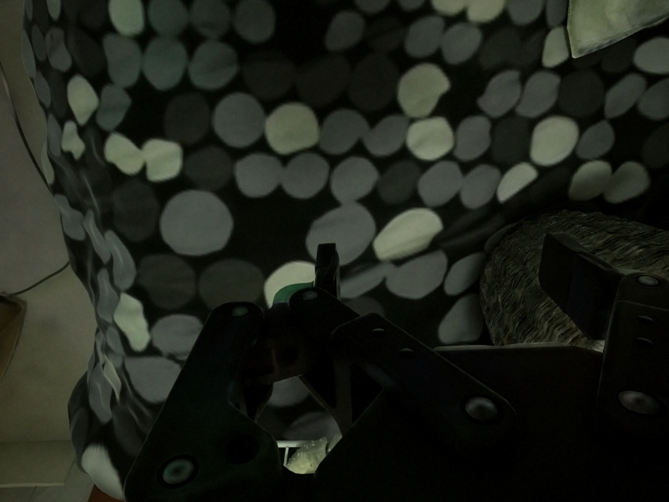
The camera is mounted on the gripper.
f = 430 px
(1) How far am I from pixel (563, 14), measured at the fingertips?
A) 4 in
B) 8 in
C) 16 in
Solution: C) 16 in
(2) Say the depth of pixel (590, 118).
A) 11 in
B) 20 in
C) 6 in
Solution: B) 20 in
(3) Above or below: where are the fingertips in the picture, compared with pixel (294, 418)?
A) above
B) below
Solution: A) above
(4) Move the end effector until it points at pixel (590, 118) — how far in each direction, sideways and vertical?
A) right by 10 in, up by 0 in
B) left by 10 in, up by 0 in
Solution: A) right by 10 in, up by 0 in
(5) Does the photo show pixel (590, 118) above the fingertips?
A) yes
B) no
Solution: A) yes
